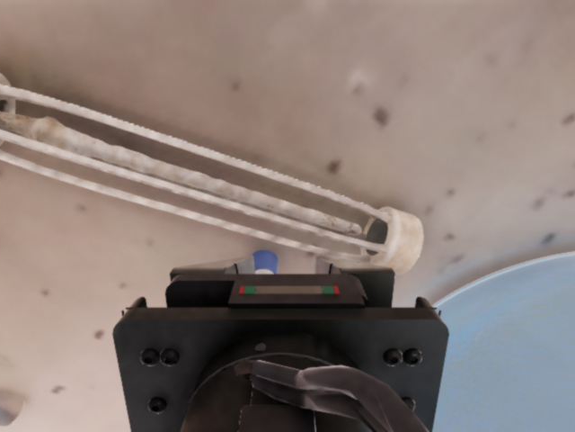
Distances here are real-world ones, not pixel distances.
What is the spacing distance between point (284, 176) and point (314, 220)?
0.031 m

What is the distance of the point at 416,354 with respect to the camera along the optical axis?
0.102 meters

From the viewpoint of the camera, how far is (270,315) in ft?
0.337

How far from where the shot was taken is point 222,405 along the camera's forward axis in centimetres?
8.1

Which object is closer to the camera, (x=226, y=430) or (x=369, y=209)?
(x=226, y=430)

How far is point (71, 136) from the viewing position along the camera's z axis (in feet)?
0.490

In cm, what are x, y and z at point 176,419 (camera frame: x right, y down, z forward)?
(-3.7, 6.8, 11.3)

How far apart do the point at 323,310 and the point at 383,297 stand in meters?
0.035

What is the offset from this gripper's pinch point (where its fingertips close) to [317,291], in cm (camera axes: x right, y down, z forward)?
(1.2, -0.6, -9.4)

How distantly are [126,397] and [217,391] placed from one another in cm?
4.5

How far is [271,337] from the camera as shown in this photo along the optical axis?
0.325ft

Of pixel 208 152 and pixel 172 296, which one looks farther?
pixel 208 152

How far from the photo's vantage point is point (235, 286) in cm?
11.6

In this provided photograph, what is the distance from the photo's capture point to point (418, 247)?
0.581 ft

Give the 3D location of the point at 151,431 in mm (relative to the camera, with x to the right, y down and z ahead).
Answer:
(-46, 73, 115)

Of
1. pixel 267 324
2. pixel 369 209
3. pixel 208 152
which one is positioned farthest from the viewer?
pixel 369 209

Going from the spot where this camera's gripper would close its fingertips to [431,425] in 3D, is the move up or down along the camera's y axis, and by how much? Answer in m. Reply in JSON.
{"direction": "down", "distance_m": 0.040}

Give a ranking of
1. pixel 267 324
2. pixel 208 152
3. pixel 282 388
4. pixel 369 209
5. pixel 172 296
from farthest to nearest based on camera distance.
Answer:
1. pixel 369 209
2. pixel 208 152
3. pixel 172 296
4. pixel 267 324
5. pixel 282 388

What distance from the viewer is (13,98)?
0.153 m

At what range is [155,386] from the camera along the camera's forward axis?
0.109 m

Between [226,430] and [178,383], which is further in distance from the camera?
[178,383]

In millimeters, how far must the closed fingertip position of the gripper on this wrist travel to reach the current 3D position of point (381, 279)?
88

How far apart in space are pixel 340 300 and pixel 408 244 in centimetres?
8.3

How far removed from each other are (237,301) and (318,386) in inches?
2.30

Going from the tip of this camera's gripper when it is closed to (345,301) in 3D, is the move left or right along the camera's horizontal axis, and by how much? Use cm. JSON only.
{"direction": "right", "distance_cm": 2.0}

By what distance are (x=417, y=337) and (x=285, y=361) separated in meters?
0.042

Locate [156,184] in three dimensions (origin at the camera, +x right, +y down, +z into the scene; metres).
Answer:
(-0.057, -0.014, 0.147)
